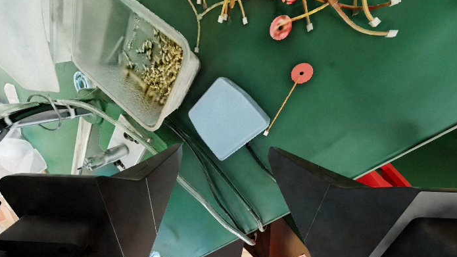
The true width of the light blue box @ <233, 124> is 3.4 in.
In this image, the depth of the light blue box @ <233, 124> is roughly 6.9 in.
